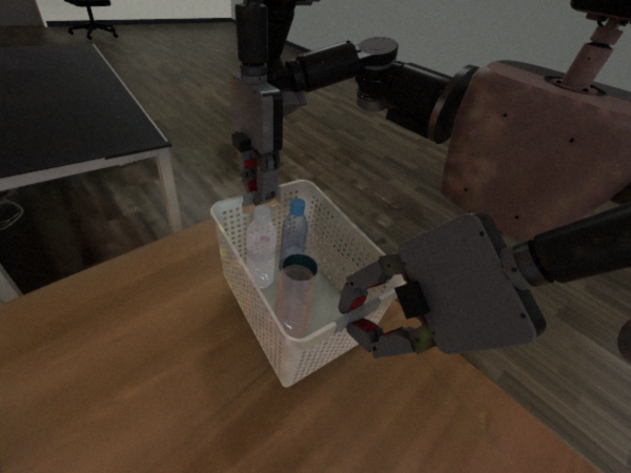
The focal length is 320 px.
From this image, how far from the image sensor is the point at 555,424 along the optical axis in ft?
4.848

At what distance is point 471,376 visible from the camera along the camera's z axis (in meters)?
0.755

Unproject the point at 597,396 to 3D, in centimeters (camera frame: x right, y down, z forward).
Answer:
(127.5, 71.8, 159.7)

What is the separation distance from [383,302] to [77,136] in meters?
1.399

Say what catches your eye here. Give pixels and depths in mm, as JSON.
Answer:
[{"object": "clear bottle", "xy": [291, 224], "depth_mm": 693}]

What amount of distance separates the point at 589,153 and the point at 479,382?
0.511 m

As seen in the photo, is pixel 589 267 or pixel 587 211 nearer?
pixel 589 267

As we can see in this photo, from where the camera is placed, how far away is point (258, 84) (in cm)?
53.8

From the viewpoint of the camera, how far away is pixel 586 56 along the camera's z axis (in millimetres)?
499

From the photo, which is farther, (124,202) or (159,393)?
(124,202)

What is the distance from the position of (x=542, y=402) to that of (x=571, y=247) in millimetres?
1614

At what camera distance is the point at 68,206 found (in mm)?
1948

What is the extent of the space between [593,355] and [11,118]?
9.711 ft

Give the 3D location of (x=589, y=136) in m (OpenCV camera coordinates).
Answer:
(0.399, -0.152, 0.484)

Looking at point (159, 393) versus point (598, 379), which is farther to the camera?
point (598, 379)

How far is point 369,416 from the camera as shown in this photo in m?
0.662

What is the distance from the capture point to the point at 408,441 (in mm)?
642

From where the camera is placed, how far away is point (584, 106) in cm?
47.6
